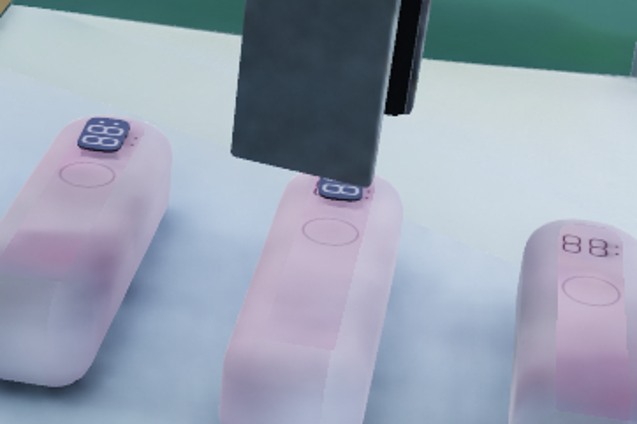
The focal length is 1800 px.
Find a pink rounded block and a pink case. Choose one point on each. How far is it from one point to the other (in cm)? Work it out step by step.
Pink rounded block: at (64, 299), depth ≈ 37.4 cm
Pink case: at (560, 373), depth ≈ 36.7 cm
Offset across the image ≈ 10.3 cm
Depth offset = 37.4 − 36.7 = 0.7 cm
Distance = √(offset across the image² + depth offset²) = √(10.3² + 0.7²) = 10.3 cm
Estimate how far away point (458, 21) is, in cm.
65.1
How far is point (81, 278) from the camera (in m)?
0.381
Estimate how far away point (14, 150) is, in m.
0.484
